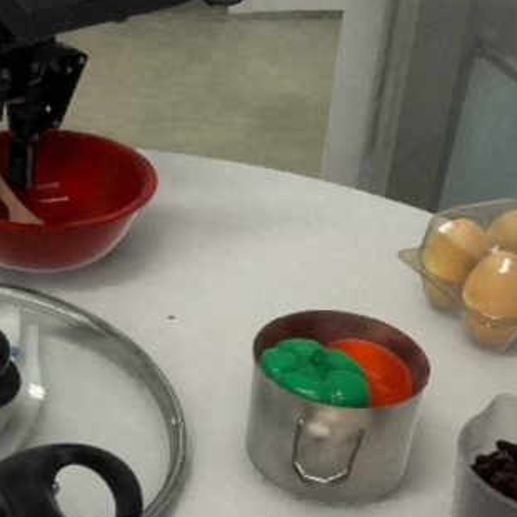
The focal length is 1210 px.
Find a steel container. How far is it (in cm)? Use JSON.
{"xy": [357, 467], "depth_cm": 62.2}
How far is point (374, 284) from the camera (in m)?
0.845
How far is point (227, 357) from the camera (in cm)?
75.5
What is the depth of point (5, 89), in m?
0.802
